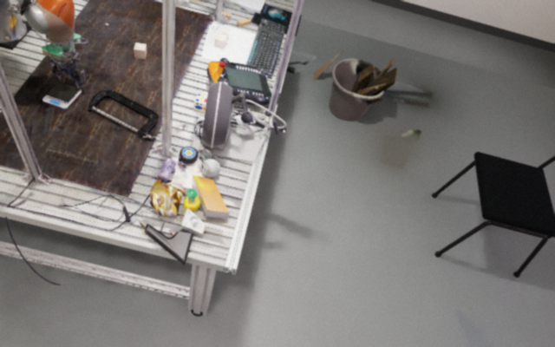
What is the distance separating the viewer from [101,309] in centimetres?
213.9

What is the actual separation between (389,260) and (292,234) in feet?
1.918

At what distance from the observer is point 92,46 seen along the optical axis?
82.81 inches

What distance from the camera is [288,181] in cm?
280.3

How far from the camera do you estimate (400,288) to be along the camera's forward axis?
2.512m

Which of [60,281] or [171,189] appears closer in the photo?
[171,189]

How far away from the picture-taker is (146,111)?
1915mm

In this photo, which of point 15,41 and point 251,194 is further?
point 15,41

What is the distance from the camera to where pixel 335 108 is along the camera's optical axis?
3175 mm

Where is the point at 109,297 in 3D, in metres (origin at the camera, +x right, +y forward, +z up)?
(-0.813, 2.179, -0.599)

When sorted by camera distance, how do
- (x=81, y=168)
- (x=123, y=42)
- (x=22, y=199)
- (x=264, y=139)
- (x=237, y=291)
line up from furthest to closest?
(x=237, y=291)
(x=123, y=42)
(x=264, y=139)
(x=81, y=168)
(x=22, y=199)

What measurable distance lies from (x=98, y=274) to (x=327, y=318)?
45.14 inches

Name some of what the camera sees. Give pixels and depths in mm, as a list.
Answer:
- computer keyboard (267, 32): 2395 mm
- purple cylinder (166, 170): 1734 mm
- gold packet (166, 203): 1649 mm
- glue gun (179, 245): 1569 mm

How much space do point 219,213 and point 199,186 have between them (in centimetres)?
13.2

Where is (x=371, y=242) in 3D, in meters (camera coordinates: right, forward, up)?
(0.556, 2.656, -0.407)

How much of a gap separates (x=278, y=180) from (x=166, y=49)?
148.5 centimetres

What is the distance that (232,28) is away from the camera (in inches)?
94.25

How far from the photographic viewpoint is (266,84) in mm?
2108
